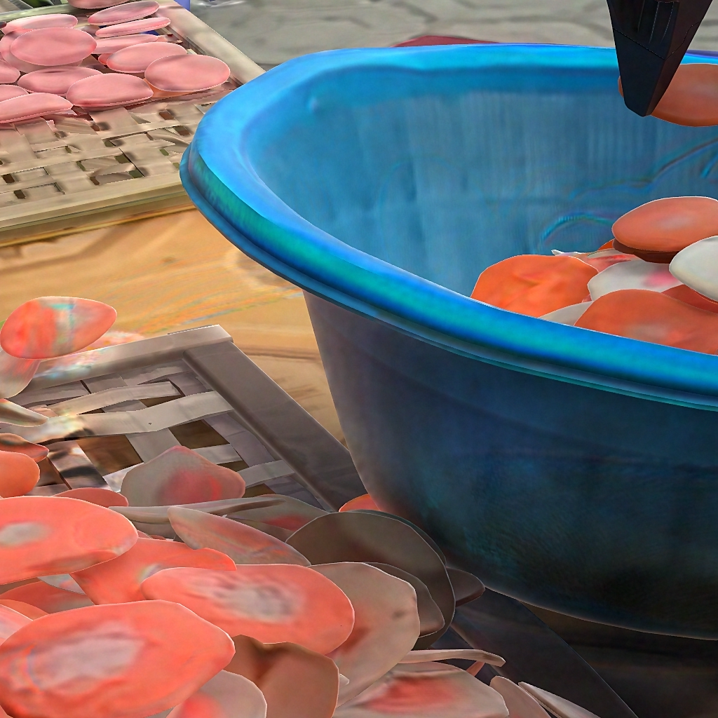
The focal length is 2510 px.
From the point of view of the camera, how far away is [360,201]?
1161mm

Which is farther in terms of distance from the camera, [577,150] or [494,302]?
[577,150]

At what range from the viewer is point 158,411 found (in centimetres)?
127.8

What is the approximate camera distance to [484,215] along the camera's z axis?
1220mm

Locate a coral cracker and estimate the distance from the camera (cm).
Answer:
(77,320), 125.2 cm

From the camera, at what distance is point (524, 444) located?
3.037 feet

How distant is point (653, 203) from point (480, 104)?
0.135m

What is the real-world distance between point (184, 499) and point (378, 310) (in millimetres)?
194

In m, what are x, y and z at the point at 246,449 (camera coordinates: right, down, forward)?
(-0.055, 0.044, 1.226)

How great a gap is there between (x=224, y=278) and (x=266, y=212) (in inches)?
22.01

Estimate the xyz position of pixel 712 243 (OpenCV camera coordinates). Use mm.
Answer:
(148, -48, 1052)

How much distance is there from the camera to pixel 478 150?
1.220 metres

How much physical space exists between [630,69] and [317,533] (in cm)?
20.9

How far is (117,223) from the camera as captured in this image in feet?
5.337

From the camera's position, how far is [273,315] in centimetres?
143.5

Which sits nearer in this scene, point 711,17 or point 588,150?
point 588,150

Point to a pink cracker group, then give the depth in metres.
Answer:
[132,88], 1.859 metres

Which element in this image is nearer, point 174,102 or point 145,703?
point 145,703

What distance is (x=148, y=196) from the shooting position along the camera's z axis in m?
1.625
